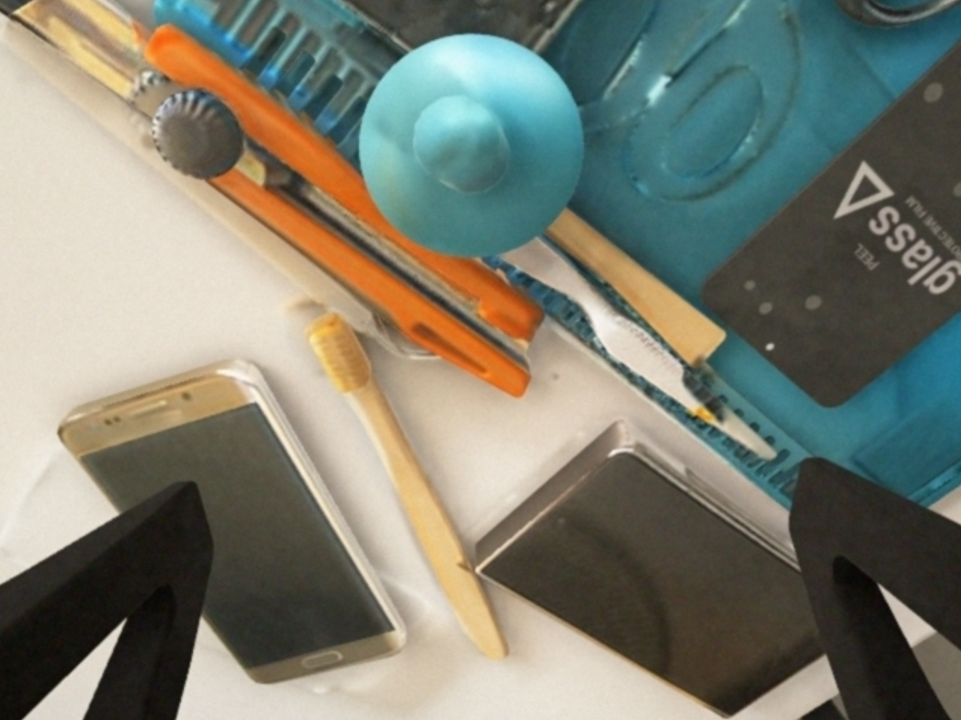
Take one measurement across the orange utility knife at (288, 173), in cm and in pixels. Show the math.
Real size ≈ 3.0 cm
Edges: (255, 220), (318, 132)
Size in pixels = √((318 − 255)² + (220 − 132)²) = 108 px
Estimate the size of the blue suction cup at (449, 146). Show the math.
Real size ≈ 5.6 cm
Edges: (359, 146), (583, 146)
Size in pixels = 583 − 359 = 224 px
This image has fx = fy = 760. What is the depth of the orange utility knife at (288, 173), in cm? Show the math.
Distance = focal length × real size ÷ size in pixels = 760 × 3.0 ÷ 108 = 21.1 cm
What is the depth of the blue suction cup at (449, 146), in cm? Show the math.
Distance = focal length × real size ÷ size in pixels = 760 × 5.6 ÷ 224 = 19.0 cm
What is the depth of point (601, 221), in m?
0.22
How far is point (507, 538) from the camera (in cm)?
26.9
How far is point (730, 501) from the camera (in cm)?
27.8
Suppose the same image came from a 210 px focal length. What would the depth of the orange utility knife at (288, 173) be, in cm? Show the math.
Distance = focal length × real size ÷ size in pixels = 210 × 3.0 ÷ 108 = 5.8 cm
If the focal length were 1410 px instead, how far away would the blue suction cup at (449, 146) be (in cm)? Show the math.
Distance = focal length × real size ÷ size in pixels = 1410 × 5.6 ÷ 224 = 35.2 cm
